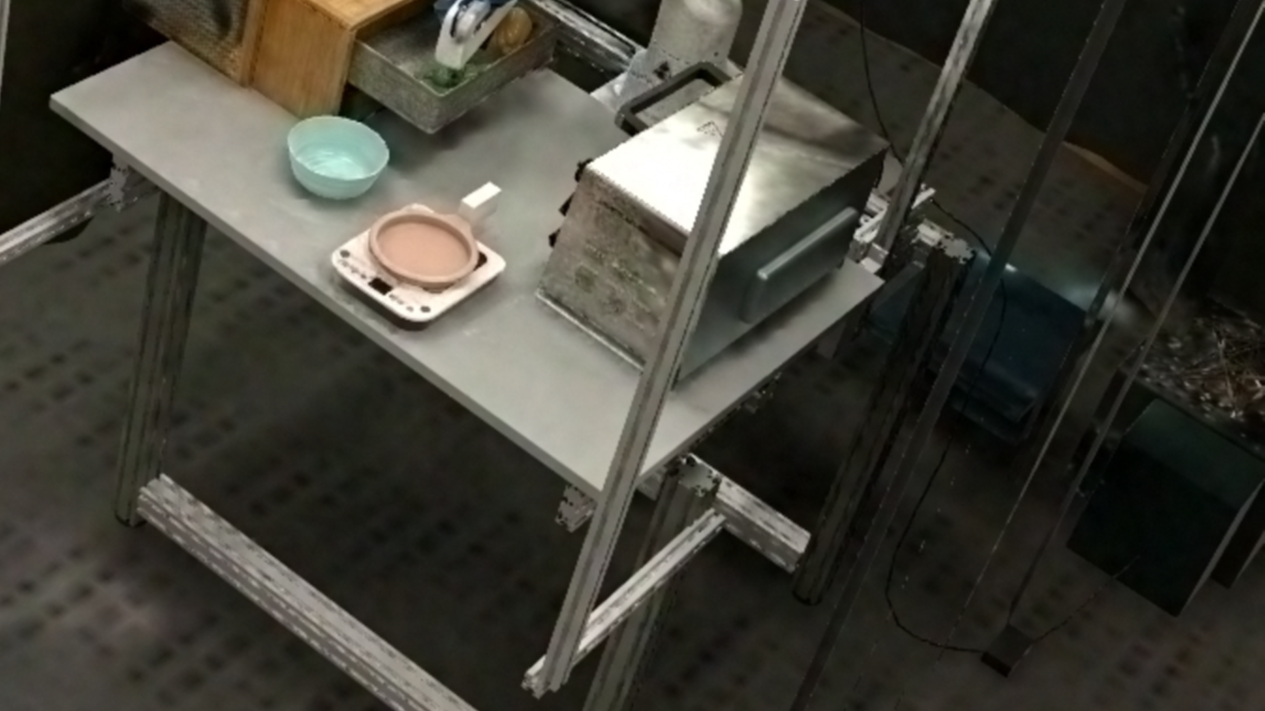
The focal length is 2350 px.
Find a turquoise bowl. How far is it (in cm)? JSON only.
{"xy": [343, 145], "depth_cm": 299.2}
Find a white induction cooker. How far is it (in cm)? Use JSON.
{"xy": [382, 300], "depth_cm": 275.3}
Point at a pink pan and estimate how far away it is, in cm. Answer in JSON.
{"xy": [429, 258], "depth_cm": 282.7}
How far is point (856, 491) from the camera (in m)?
3.642
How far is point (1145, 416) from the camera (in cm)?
393.5
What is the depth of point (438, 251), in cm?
284.2
